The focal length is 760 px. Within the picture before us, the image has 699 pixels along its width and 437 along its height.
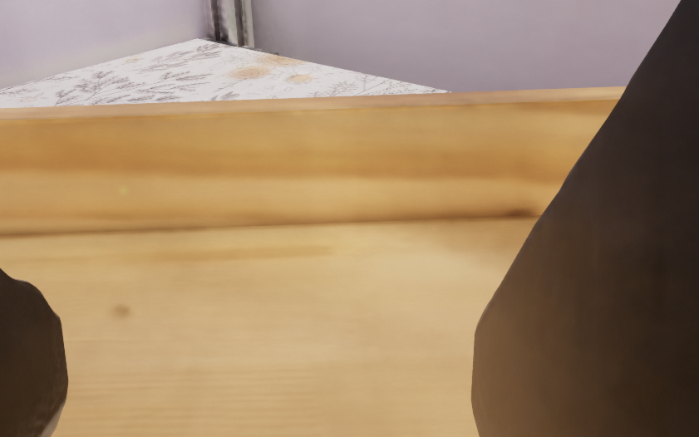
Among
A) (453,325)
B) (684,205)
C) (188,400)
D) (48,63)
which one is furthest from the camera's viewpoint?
(48,63)

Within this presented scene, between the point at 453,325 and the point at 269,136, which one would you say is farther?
the point at 269,136

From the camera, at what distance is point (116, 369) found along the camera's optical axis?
0.216 meters

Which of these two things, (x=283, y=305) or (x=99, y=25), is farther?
(x=99, y=25)

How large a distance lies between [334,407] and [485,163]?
0.399 feet

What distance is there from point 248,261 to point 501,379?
7.84 inches

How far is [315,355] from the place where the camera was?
0.219 meters

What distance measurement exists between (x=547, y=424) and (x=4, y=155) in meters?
0.261

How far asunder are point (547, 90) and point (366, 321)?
0.379 feet

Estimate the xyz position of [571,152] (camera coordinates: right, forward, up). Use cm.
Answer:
(8.2, 28.1, 2.5)

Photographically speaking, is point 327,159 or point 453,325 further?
point 327,159

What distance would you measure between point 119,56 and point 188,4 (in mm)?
78

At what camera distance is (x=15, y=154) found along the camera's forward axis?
27.7cm

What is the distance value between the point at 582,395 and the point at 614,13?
1.474 ft

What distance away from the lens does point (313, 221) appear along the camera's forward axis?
292 millimetres

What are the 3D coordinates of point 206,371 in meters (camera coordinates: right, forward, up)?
(-0.040, 0.214, -0.043)

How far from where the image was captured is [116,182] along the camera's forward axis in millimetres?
282

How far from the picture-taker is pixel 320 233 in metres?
0.285

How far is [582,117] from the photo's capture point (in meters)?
0.275

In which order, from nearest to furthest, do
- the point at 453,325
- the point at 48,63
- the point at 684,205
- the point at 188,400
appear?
the point at 684,205, the point at 188,400, the point at 453,325, the point at 48,63

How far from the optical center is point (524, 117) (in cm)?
27.4

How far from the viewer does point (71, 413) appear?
201 millimetres

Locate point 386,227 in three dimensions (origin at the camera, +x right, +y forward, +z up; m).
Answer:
(0.014, 0.288, -0.003)
